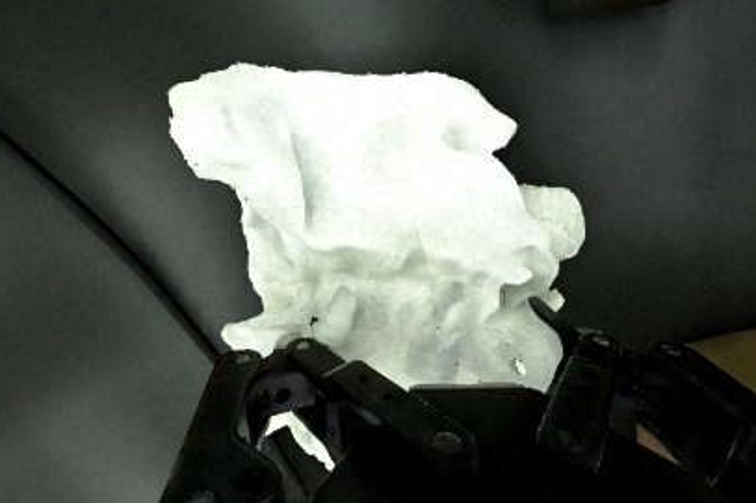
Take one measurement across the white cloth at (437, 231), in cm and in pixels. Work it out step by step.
Physical span ≈ 14.7 cm
Endpoints: (241, 222), (584, 239)
Apparent span = √((584 - 241)² + (239 - 222)²) = 343 px
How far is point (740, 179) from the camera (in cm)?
16.9
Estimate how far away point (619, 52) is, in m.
0.15
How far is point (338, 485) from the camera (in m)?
0.07
